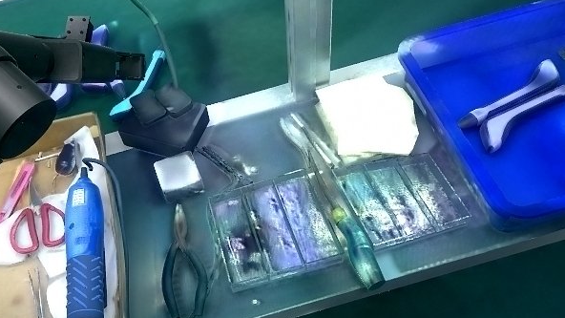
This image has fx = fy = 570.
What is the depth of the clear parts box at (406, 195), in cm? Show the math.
Actual span ≈ 12.5 cm
Opposite edges: (349, 213), (448, 182)
Span in pixels = √((448 − 349)² + (213 − 182)²) = 104 px
Distance from the camera = focal length × actual span / span in pixels = 570 × 12.5 / 104 = 68.5 cm
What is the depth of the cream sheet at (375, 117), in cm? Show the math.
Actual span ≈ 11.0 cm
Opposite edges: (332, 127), (414, 110)
Span in pixels = √((414 − 332)² + (127 − 110)²) = 84 px
Distance from the camera = focal length × actual span / span in pixels = 570 × 11.0 / 84 = 74.6 cm
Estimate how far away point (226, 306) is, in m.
0.654
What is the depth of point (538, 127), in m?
0.732
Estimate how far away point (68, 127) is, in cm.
80.1
